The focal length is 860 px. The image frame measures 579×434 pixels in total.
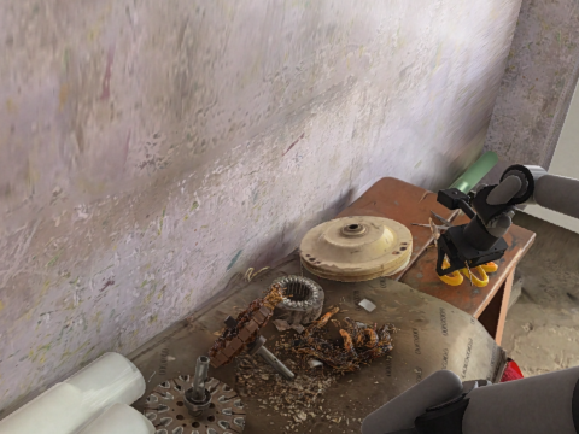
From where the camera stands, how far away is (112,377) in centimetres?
115.3

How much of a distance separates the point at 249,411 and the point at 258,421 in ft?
0.073

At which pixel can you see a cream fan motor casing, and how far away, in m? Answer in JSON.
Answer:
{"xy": [327, 244], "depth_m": 1.497}

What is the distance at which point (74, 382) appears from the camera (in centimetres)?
112.3

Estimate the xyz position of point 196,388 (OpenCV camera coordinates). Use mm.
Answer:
(-122, 225, 1124)

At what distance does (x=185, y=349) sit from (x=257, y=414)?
0.166 meters

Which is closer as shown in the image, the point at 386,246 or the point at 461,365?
the point at 461,365

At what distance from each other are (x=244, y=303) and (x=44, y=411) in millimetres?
443

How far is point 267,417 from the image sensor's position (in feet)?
4.021

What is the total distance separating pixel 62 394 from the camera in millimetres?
1095

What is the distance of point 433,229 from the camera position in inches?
64.39

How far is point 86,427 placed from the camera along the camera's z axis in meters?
1.098

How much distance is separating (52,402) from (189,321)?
33.3cm

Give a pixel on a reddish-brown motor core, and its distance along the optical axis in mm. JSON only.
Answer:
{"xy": [258, 311], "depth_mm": 1235}

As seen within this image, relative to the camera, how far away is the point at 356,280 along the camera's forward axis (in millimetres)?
1446

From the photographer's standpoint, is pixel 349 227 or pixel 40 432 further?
pixel 349 227

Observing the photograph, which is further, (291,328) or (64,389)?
(291,328)

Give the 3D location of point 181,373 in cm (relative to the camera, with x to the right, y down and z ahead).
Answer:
(-16.0, 23.2, 127.5)

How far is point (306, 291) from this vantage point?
1.448m
